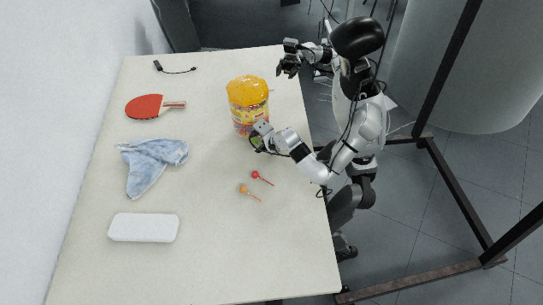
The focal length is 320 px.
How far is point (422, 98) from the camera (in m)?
2.340
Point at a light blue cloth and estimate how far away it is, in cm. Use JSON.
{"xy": [150, 166], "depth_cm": 114.3}
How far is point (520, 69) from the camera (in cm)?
191.8
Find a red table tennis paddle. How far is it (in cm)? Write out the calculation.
Position in the image: (158, 106)
Opposite edges: (125, 106), (185, 106)
Apparent size = 185 - 125 = 60 px
Physical size: about 25.3 cm
Distance = focal length * physical size / apparent size = 320 * 25.3 / 60 = 134.9 cm
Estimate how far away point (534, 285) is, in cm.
167.0
